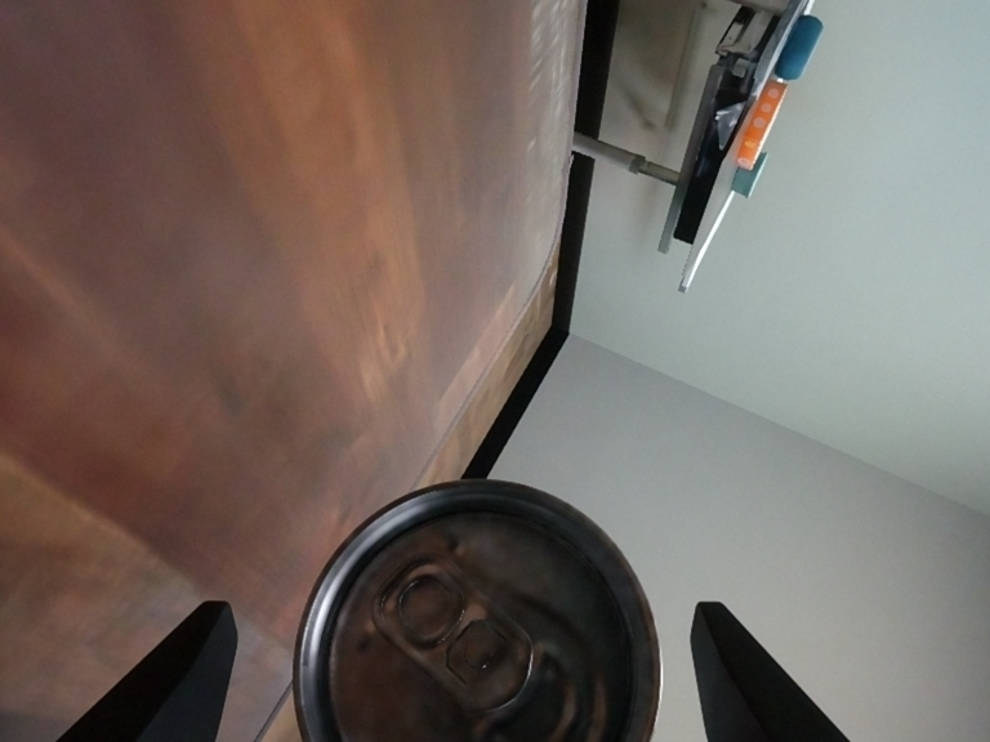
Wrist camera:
**How much must you move, and which ways, to put your fingers on the spot at pixel [369, 159]? No need to be exact.**
Left by 4 centimetres, up by 4 centimetres and forward by 16 centimetres

**From the wrist cam's point of view, where is the spot at pixel [196, 159] relative to the gripper's aim, horizontally and vertically? No need to be exact.**
Left by 6 centimetres and up by 6 centimetres

**how far left or right do the fingers have to go to be in line with the spot at pixel [132, 340]
No need to be exact.**
Left by 8 centimetres

**Gripper frame: the spot at pixel [132, 340]'s up/down offset from the tool axis? No need to be exact.**
Up by 2 centimetres

**Determine the axial distance between the fingertips and the spot at pixel [132, 340]. No need to be exact.**
7 centimetres

